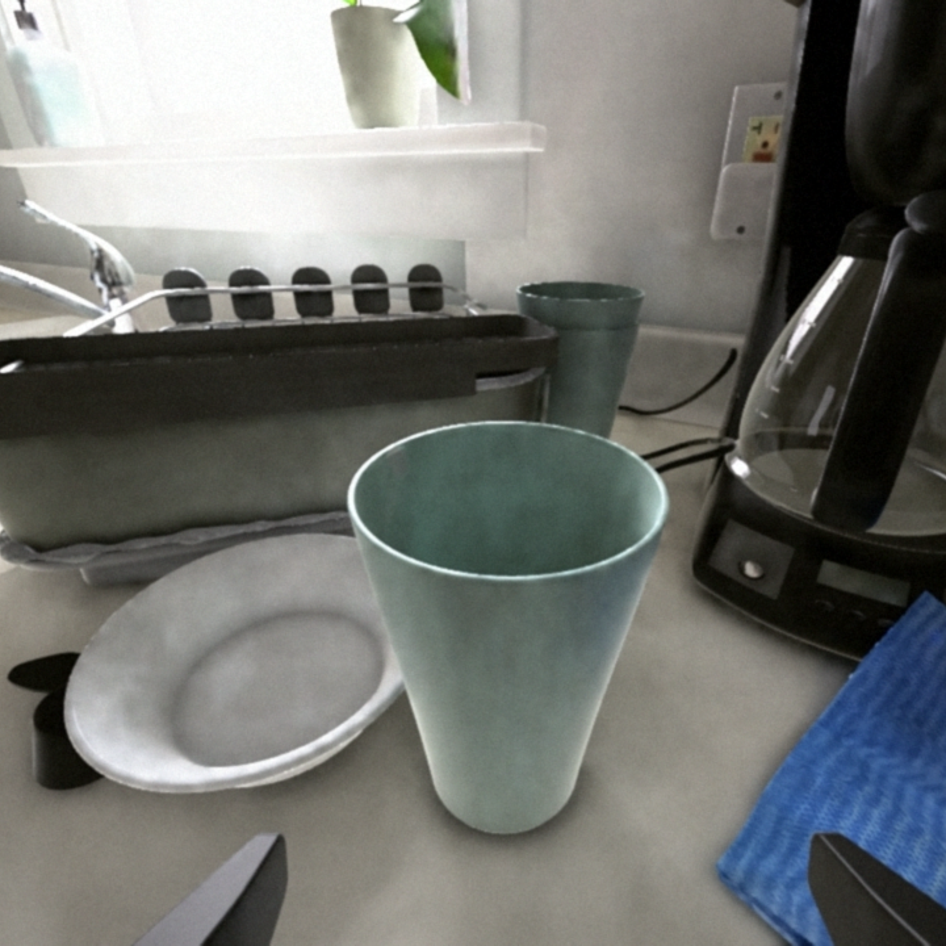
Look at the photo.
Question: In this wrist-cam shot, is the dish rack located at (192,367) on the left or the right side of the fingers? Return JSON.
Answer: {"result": "left"}

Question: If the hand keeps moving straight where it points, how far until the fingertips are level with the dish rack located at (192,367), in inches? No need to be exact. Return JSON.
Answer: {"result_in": 6}

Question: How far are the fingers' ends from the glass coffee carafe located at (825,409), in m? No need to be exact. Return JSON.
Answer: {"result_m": 0.26}

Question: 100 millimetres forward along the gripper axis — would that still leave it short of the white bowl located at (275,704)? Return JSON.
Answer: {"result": true}

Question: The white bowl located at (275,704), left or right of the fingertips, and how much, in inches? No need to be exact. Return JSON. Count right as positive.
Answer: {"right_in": -4}

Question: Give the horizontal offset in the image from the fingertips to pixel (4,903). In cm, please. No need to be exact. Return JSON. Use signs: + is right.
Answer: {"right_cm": -16}

